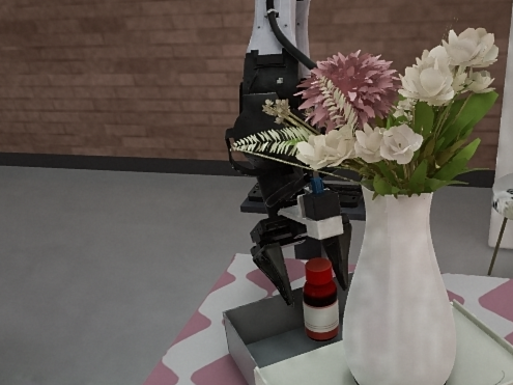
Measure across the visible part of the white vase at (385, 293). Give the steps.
Real size ≈ 8.8 cm
Opposite edges: (348, 293), (447, 293)
Size in pixels = 447 - 348 = 99 px
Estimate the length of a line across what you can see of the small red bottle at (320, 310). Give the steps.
Real size ≈ 4.2 cm
Opposite edges: (303, 312), (338, 310)
Size in pixels = sqrt((338 - 303)^2 + (312 - 310)^2) = 35 px
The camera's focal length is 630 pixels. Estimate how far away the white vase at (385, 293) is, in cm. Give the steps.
Depth = focal length * real size / size in pixels = 630 * 8.8 / 99 = 56.0 cm
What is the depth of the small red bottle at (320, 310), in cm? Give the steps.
Depth = focal length * real size / size in pixels = 630 * 4.2 / 35 = 75.6 cm
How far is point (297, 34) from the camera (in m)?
0.92
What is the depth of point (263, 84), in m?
0.75
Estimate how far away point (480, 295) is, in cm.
84.3
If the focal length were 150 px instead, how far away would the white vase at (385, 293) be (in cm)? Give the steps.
Depth = focal length * real size / size in pixels = 150 * 8.8 / 99 = 13.3 cm
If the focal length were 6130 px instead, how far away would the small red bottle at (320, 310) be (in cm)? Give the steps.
Depth = focal length * real size / size in pixels = 6130 * 4.2 / 35 = 735.6 cm
